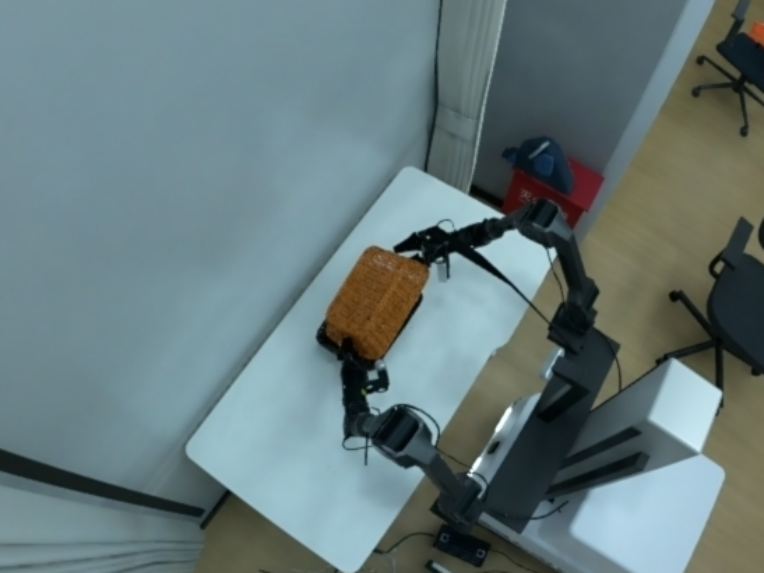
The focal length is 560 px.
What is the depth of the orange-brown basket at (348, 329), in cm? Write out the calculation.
Actual size ≈ 18.6 cm
Edges: (343, 282), (405, 319)
Size in the image = √((405 - 343)² + (319 - 282)²) = 72 px
Distance from the camera = focal length × actual size / size in the image = 560 × 18.6 / 72 = 144.7 cm
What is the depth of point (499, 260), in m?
1.681
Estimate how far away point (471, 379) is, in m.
1.545
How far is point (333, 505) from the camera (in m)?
1.444
